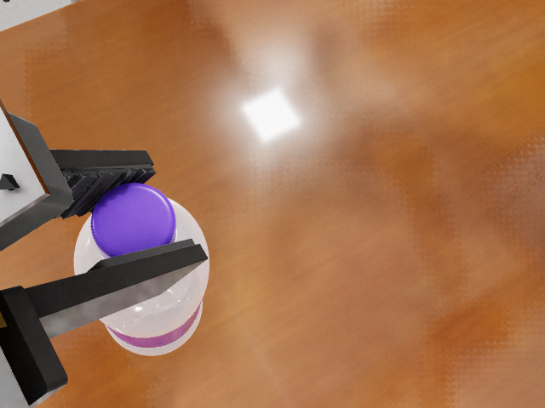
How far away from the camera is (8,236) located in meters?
0.135

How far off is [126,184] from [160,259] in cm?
3.6

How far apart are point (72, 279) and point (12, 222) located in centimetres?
3.8

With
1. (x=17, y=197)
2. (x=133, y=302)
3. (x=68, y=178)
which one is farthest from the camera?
(x=133, y=302)

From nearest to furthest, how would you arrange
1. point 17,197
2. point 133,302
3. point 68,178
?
point 17,197
point 68,178
point 133,302

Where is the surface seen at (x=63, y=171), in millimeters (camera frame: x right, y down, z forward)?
(-66, -10, 188)

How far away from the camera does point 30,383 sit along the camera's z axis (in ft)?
0.459

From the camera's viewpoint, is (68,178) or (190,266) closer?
(68,178)

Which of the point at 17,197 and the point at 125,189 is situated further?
the point at 125,189

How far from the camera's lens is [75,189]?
19.8 cm

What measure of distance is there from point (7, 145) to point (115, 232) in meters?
0.090

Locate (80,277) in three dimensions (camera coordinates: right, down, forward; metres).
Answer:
(-0.054, 0.021, 0.168)

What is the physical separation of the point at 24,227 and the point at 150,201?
81mm

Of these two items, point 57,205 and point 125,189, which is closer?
point 57,205

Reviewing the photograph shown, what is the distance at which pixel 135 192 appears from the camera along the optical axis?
0.215 metres

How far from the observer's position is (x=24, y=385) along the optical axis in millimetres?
141

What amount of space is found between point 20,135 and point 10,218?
0.019 meters

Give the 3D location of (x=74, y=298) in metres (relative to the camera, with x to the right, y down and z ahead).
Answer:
(-0.054, 0.026, 0.162)

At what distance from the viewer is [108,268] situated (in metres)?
0.177

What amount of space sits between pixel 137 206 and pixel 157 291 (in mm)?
32

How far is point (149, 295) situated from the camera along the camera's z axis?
0.707 ft

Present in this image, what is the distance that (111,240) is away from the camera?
0.208 m

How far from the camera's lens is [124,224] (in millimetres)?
210
